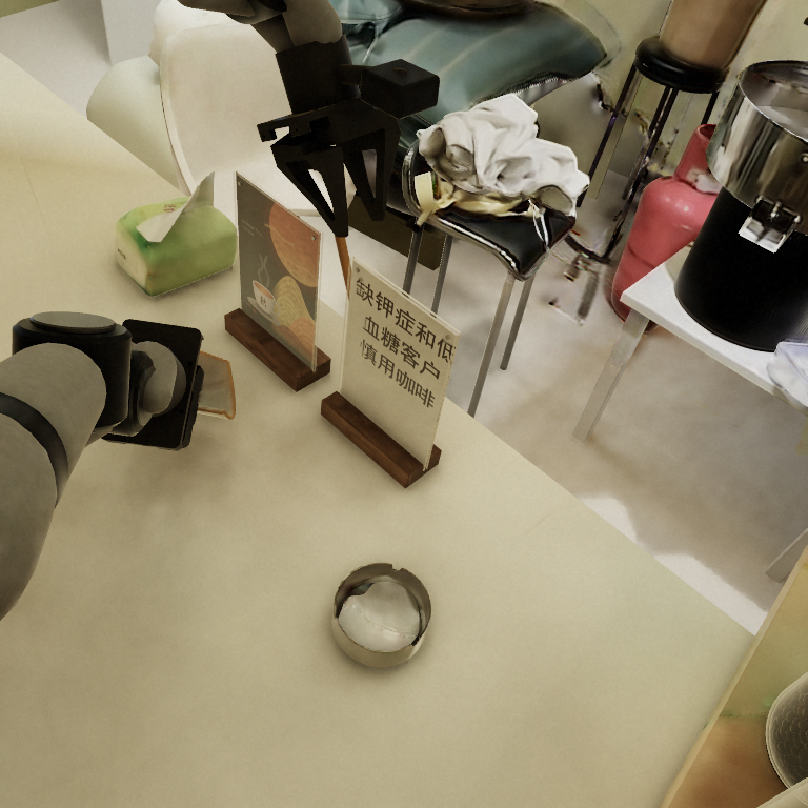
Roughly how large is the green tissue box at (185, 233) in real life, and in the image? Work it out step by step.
Actual size ≈ 14.7 cm
Endpoints: (115, 261), (227, 217)
Size in pixels = √((227 - 115)² + (261 - 217)²) = 120 px
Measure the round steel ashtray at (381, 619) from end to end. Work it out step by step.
Actual size ≈ 8.6 cm
Endpoints: (381, 563), (381, 666)
Size in pixels = 666 - 563 = 103 px
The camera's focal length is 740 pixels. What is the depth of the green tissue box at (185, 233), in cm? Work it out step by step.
Distance from the camera = focal length · actual size / size in pixels = 740 · 14.7 / 120 = 90.7 cm
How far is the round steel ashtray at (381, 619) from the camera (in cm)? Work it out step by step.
Distance from the camera = focal length · actual size / size in pixels = 740 · 8.6 / 103 = 61.8 cm
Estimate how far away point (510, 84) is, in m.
2.185
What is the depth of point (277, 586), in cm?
64.6
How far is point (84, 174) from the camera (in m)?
1.034
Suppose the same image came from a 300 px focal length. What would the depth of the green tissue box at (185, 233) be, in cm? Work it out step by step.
Distance from the camera = focal length · actual size / size in pixels = 300 · 14.7 / 120 = 36.8 cm
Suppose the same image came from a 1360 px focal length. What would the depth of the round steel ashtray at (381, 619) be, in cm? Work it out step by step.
Distance from the camera = focal length · actual size / size in pixels = 1360 · 8.6 / 103 = 113.6 cm
